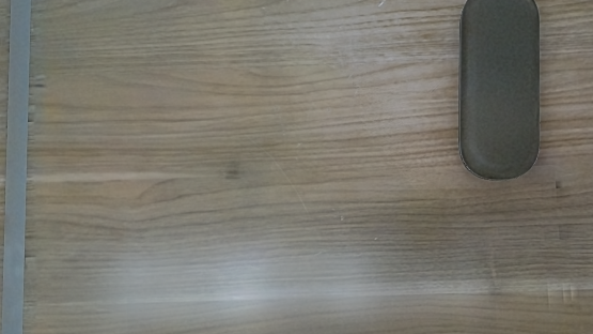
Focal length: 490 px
- I'm trying to tell which is farther from the camera, the point at 57,229 or the point at 464,218. Answer in JSON.
- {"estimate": "point at 57,229"}
- what depth is the black glasses case near 494,131 at
(in meters) Answer in JSON.
- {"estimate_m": 0.368}
- Guess how far the point at 435,228 is from the lens. (in meters) Answer in JSON.
- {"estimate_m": 0.402}
- What is the distance between the camera and the point at 471,47 (meters)? Answer in JSON.
- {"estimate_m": 0.379}
- Determine the distance from the point at 346,164 to the black glasses case near 494,131. (in meters) Answer in JSON.
- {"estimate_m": 0.127}
- Checking: how far is the point at 571,323 from my camera right now (meters)? Answer in JSON.
- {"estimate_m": 0.372}
- Report the depth value at the point at 591,278. (in meters) Answer in JSON.
- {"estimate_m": 0.372}
- Tell me the distance from the camera to the point at 346,164. (in meters) Answer in JSON.
- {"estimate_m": 0.423}
